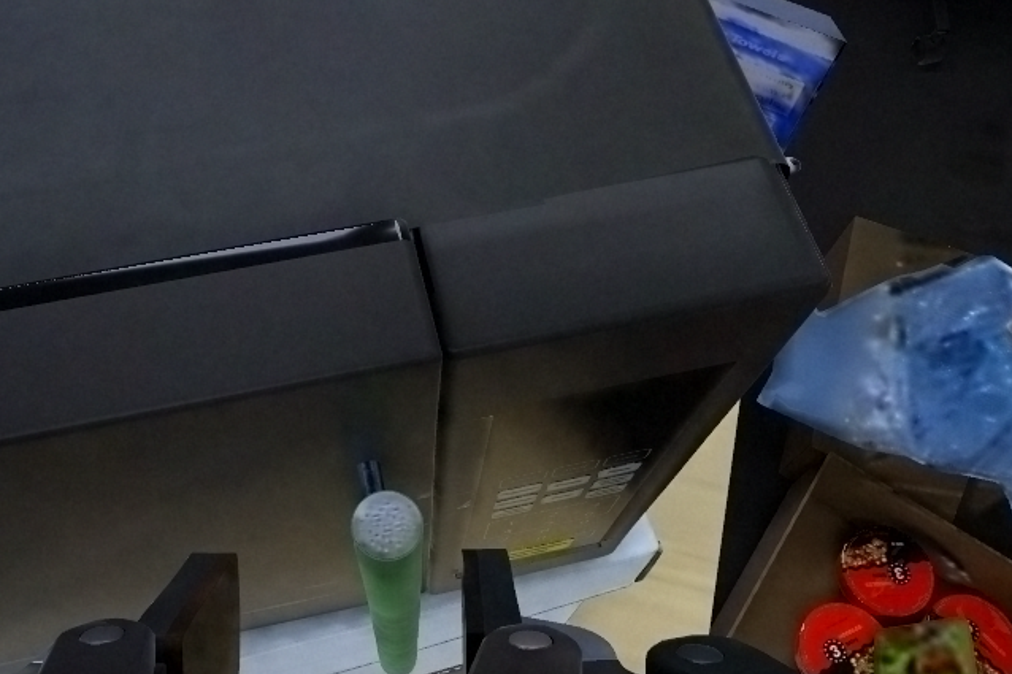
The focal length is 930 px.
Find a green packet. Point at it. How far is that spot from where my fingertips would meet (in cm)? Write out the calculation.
Where the fingertips would meet: at (350, 603), depth ≈ 15.6 cm
Green packet: at (946, 657), depth ≈ 134.9 cm
Ahead = object depth − fingertip depth = 134.9 − 15.6 = 119.3 cm
Right of the fingertips ≈ 76.5 cm
Down from the fingertips ≈ 44.1 cm
Distance = √(ahead² + right² + down²) = √(119.3² + 76.5² + 44.1²) = 148.4 cm
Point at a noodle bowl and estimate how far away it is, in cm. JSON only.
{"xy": [876, 581], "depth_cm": 142.6}
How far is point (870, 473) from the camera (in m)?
1.442
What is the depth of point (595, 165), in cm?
19.6
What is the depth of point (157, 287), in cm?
17.7
